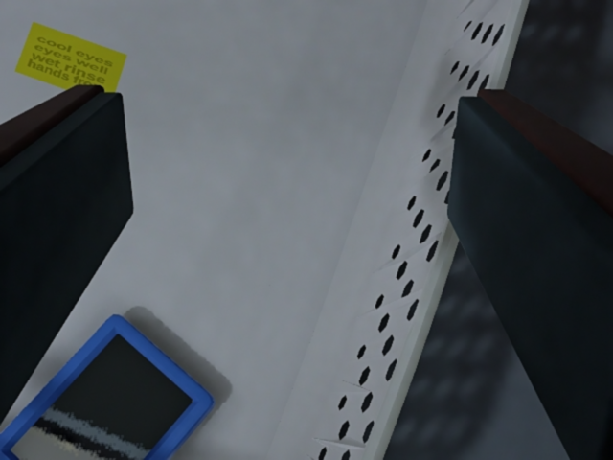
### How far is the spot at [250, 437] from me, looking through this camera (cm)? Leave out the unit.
20.0

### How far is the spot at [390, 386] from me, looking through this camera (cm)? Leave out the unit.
13.4

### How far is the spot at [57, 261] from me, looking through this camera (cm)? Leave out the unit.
7.4

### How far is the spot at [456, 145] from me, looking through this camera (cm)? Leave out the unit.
10.1

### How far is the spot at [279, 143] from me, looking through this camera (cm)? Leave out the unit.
22.9

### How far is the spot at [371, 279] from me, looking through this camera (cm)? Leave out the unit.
20.0

